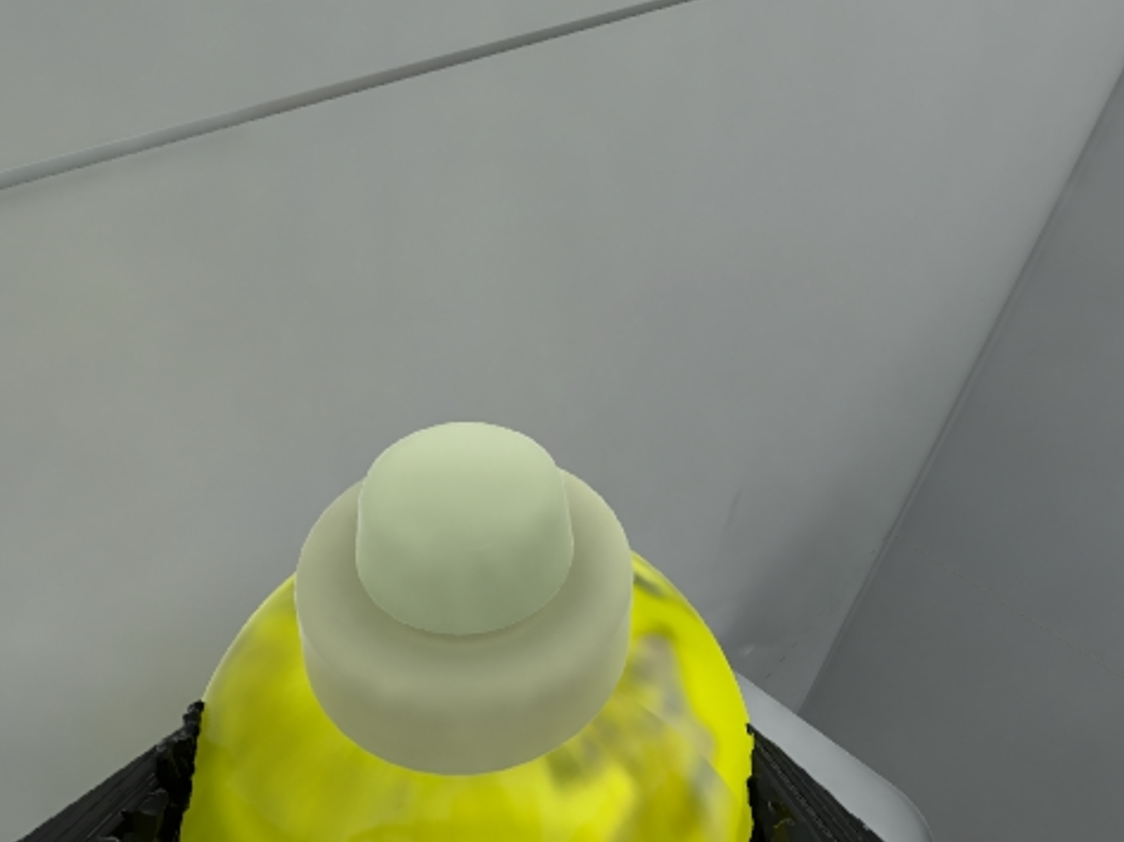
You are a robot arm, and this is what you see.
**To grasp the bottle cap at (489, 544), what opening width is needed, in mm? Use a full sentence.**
The real-world width of the bottle cap at (489, 544) is close to 16 mm.

